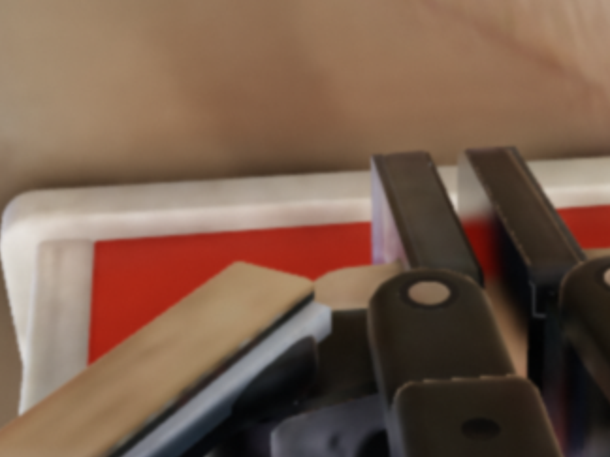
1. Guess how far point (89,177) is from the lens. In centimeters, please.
It's 22.5 cm away.
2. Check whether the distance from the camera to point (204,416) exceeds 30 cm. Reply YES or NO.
NO
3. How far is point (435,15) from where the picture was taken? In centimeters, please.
It's 21.1 cm away.
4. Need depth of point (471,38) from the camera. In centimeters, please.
Roughly 21.4 cm from the viewpoint.
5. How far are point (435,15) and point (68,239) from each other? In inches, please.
approx 2.9 in
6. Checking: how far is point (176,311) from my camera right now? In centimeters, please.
Around 11.9 cm.
